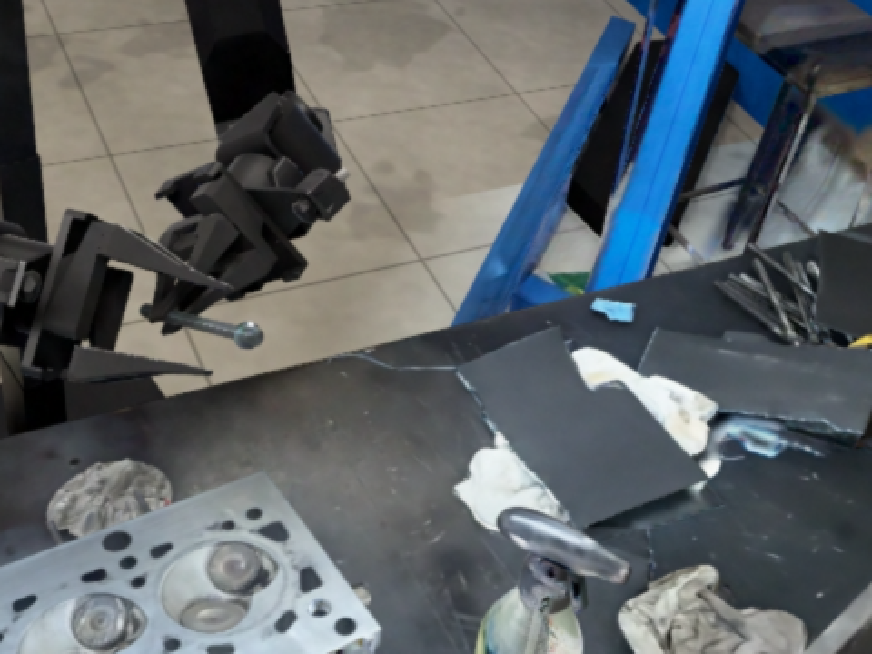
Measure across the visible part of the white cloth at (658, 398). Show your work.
True span: about 15.2 cm
Edges: (585, 348), (709, 434)
Span in pixels = sqrt((709 - 585)^2 + (434 - 348)^2) = 151 px
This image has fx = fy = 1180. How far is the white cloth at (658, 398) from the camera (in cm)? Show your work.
Depth = focal length * true span / span in pixels = 1180 * 15.2 / 151 = 118.8 cm
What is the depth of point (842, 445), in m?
1.153
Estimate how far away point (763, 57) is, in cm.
216.8
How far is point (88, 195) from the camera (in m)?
2.608
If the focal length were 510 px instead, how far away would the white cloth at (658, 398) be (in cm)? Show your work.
Depth = focal length * true span / span in pixels = 510 * 15.2 / 151 = 51.3 cm
